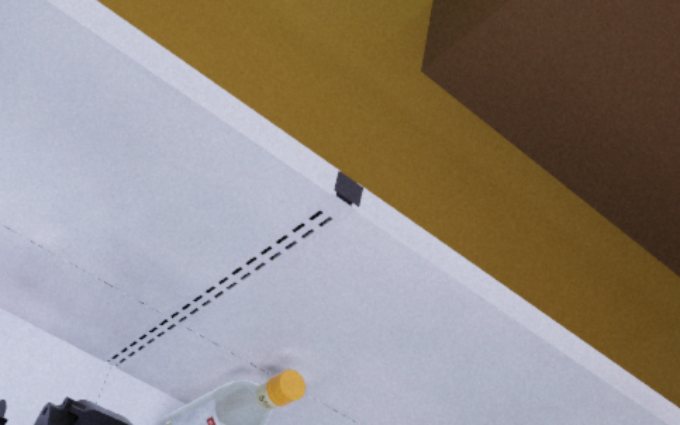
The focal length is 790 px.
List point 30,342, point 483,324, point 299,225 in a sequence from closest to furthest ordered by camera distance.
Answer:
point 299,225 < point 483,324 < point 30,342

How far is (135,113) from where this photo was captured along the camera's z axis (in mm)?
628

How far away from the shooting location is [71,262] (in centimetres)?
80.9

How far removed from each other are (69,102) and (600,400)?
0.60 meters

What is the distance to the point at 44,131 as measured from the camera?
26.08 inches

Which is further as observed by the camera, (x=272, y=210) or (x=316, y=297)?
(x=316, y=297)

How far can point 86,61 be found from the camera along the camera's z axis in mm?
595

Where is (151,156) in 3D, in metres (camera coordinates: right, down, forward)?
(-0.160, -0.047, 0.664)

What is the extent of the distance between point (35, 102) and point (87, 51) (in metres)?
0.08

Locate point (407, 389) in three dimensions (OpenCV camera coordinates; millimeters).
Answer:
(75, 197, 882)

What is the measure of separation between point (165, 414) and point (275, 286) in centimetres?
32.4

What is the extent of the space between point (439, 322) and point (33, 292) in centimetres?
45.4

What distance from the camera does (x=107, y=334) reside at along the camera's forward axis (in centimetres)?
91.1

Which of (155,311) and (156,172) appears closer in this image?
(156,172)

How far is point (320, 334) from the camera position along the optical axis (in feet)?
2.72

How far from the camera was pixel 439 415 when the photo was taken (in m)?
0.92

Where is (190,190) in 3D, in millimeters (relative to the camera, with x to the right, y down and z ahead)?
(-131, -19, 688)

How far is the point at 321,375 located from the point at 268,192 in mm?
302

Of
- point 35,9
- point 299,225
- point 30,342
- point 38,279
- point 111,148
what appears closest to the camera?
point 35,9

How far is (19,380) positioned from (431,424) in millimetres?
486

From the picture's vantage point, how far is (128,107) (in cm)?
62.4

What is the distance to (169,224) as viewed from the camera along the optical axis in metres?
0.73

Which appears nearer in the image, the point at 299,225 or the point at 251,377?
the point at 299,225
